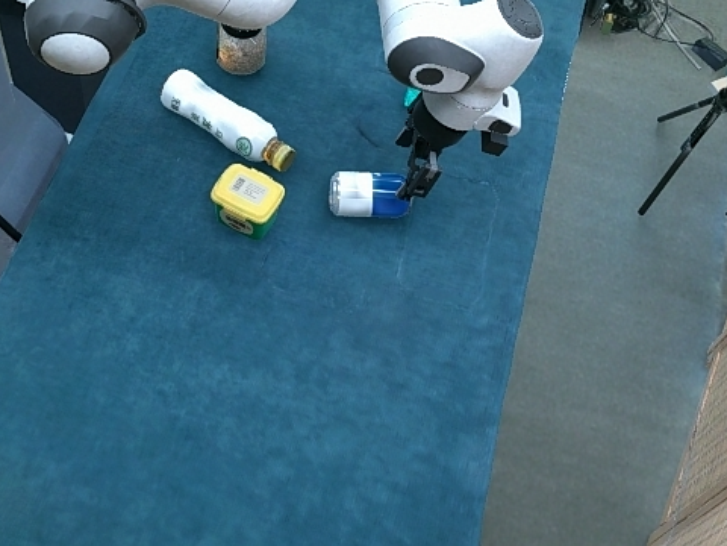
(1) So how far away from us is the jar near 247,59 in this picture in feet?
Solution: 5.1 feet.
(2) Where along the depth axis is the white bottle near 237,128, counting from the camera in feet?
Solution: Estimated at 4.9 feet.
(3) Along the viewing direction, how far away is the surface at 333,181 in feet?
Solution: Depth: 4.8 feet.
